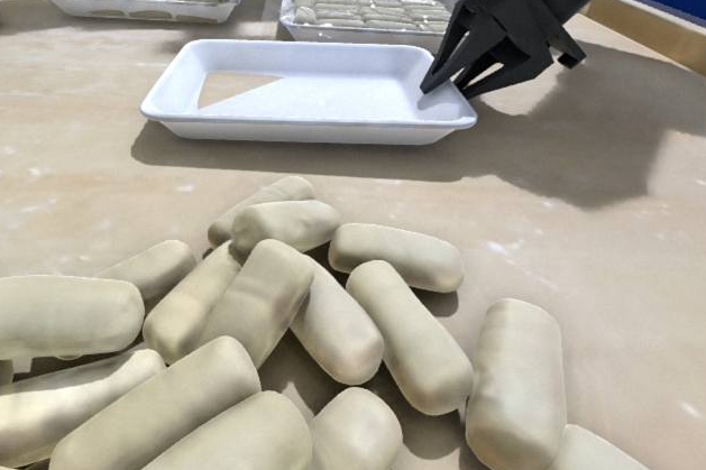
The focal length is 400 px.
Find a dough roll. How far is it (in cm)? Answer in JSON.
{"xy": [514, 433], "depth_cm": 13.0}
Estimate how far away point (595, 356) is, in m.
0.179
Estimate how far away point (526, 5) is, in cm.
27.8
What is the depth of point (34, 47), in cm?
41.9
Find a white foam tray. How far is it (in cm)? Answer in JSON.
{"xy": [365, 76], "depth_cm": 40.4}
